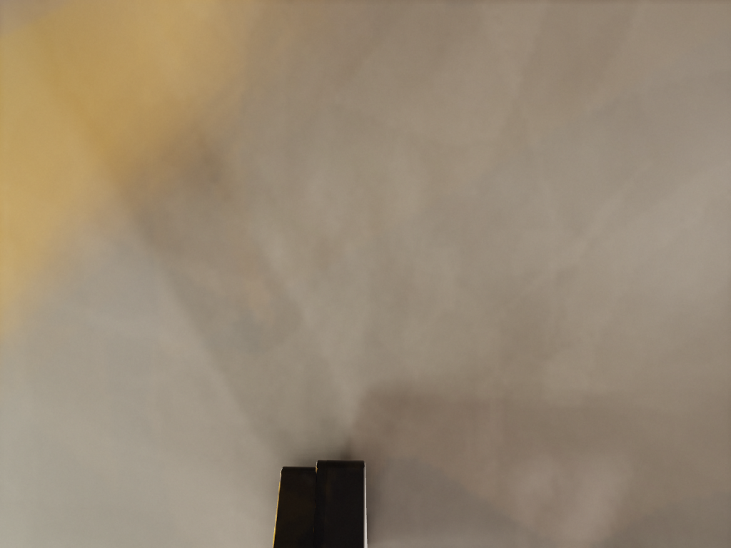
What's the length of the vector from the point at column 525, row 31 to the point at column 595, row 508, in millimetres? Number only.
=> 57
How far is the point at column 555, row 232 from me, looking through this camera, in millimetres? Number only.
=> 84
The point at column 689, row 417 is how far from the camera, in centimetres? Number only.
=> 8.4
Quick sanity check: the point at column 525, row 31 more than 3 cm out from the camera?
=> yes
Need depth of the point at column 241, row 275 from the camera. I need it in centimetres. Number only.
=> 11.1
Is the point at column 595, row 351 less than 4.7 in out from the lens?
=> yes
